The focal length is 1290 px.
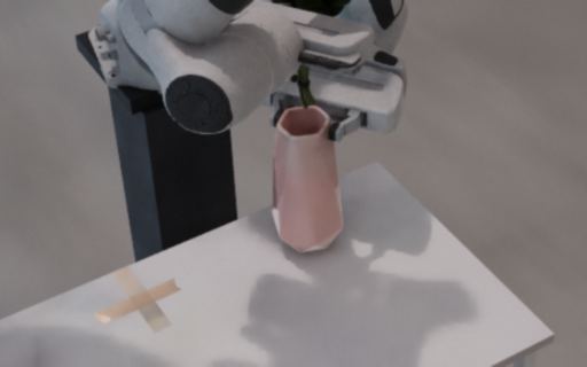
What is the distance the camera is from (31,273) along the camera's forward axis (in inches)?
109.15

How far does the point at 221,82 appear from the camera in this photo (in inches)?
50.49

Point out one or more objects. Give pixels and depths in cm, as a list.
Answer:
- pink vase [303, 149]: 159.8 cm

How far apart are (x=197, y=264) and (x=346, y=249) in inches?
7.81

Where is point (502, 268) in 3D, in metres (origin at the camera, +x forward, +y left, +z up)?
(2.737, -0.442, -0.181)

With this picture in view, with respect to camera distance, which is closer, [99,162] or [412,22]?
[99,162]

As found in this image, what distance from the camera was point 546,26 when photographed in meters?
3.406

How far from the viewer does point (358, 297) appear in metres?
1.653

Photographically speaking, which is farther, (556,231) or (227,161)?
(556,231)

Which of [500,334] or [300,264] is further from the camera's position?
[300,264]

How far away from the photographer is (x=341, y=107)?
5.398ft

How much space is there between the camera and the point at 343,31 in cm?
143.8

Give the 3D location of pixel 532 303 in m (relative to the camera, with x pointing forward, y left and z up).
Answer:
(2.660, -0.491, -0.246)

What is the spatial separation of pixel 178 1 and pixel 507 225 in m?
1.681

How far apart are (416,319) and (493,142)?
4.889 feet

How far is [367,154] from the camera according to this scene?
3.036m

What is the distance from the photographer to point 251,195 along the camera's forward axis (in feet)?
9.643

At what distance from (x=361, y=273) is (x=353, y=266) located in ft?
0.054
